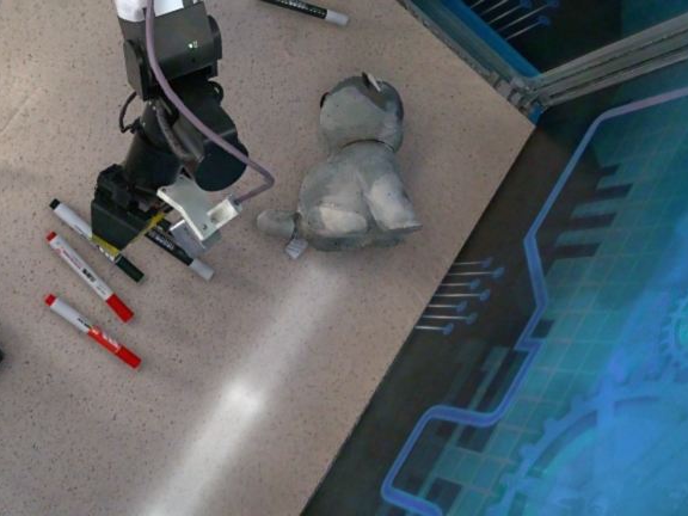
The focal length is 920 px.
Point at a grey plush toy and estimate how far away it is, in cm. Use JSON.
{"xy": [379, 207], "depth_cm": 115.6}
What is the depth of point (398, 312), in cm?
128.8
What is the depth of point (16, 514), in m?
1.099
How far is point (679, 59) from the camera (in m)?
1.150
